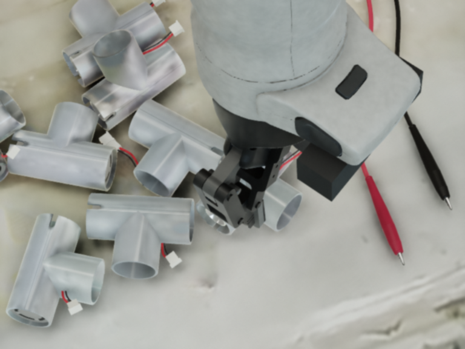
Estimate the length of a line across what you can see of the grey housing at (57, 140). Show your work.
Physical span ≈ 7.5 cm
Endpoints: (14, 132), (116, 151)
Apparent span = sqrt((116 - 14)^2 + (151 - 132)^2) = 104 px
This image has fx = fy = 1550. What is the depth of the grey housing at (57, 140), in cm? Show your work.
Distance = focal length * physical span / apparent span = 1550 * 7.5 / 104 = 111.8 cm
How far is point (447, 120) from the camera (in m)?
1.136
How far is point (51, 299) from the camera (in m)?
1.061
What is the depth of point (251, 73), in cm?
84.6
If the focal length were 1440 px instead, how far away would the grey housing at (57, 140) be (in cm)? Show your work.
Distance = focal length * physical span / apparent span = 1440 * 7.5 / 104 = 103.8 cm
